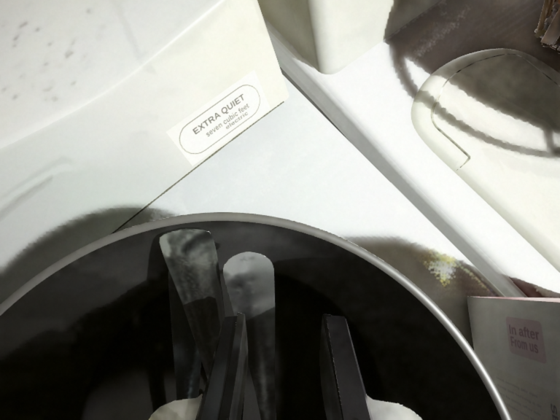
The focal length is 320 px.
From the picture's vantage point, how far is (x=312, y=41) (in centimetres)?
22.8

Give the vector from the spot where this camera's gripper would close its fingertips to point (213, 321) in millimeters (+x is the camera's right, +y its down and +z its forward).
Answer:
(-26, 0, 14)

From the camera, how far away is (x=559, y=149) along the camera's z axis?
21.8cm

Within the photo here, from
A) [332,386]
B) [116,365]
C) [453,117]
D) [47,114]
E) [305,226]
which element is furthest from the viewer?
[453,117]

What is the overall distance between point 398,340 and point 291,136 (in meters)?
0.156

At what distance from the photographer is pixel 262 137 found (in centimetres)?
23.7

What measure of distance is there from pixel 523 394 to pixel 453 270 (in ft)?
0.248

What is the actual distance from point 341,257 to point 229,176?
5.44 inches

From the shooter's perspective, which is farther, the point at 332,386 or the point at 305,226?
the point at 305,226

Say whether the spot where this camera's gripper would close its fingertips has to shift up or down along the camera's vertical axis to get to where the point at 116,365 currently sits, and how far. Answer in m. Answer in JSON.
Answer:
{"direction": "down", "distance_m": 0.051}

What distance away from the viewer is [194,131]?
214 millimetres

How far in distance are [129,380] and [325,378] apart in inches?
5.94

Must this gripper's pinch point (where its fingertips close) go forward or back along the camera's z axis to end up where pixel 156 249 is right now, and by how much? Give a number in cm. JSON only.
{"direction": "forward", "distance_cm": 1.9}

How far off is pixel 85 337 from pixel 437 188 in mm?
229

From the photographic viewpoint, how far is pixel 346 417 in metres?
0.068

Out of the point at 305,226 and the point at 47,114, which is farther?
the point at 47,114

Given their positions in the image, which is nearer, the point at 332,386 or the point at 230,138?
the point at 332,386

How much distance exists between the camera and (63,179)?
181 millimetres

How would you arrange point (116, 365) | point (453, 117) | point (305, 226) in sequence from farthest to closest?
point (453, 117), point (116, 365), point (305, 226)

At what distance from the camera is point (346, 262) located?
0.366 ft

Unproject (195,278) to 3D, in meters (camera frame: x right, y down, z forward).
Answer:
(-0.030, 0.024, 0.111)

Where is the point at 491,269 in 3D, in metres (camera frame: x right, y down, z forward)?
(0.143, 0.040, 0.213)

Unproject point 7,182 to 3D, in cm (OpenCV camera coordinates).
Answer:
(-14.2, -1.4, 16.5)

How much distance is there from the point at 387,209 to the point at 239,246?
12.7cm

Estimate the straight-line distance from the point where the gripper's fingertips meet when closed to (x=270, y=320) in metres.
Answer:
0.013

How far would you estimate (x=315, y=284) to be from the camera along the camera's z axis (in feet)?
0.601

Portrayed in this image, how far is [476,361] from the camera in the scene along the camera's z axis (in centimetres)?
9.3
